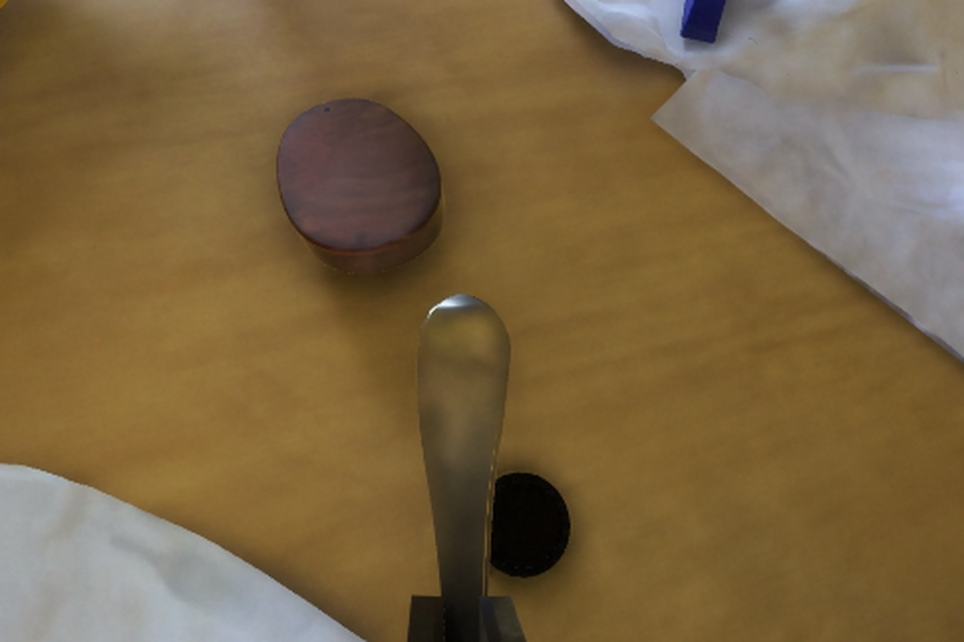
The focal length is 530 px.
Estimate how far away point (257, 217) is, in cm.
19.8
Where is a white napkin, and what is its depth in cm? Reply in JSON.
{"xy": [871, 114], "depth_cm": 22.8}
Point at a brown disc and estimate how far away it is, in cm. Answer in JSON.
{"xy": [356, 209], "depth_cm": 16.8}
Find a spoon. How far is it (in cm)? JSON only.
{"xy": [474, 374], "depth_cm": 12.8}
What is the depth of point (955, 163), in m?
0.223
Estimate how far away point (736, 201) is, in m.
0.213
